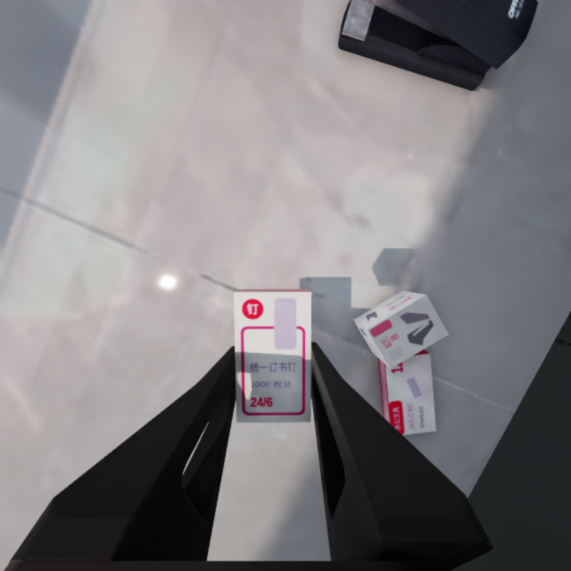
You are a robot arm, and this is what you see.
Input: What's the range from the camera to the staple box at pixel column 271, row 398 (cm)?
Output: Depth: 10.8 centimetres.
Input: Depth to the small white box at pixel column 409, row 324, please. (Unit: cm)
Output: Roughly 15.7 centimetres.
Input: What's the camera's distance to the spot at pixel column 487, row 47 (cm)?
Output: 14.6 centimetres or so.
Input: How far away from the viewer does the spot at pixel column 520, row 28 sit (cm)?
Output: The depth is 13.7 centimetres.
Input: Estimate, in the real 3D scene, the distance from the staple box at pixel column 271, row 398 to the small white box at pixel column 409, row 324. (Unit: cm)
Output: Close to 11.3 centimetres.
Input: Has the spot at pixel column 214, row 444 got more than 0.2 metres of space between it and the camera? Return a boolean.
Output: false
